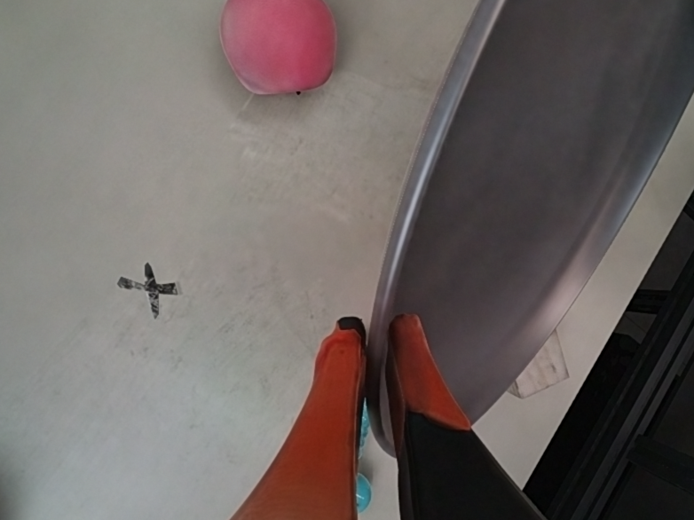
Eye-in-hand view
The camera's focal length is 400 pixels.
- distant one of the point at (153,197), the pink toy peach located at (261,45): The point at (153,197)
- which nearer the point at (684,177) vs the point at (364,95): The point at (364,95)
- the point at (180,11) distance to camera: 32 centimetres
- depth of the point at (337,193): 34 centimetres
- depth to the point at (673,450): 38 centimetres
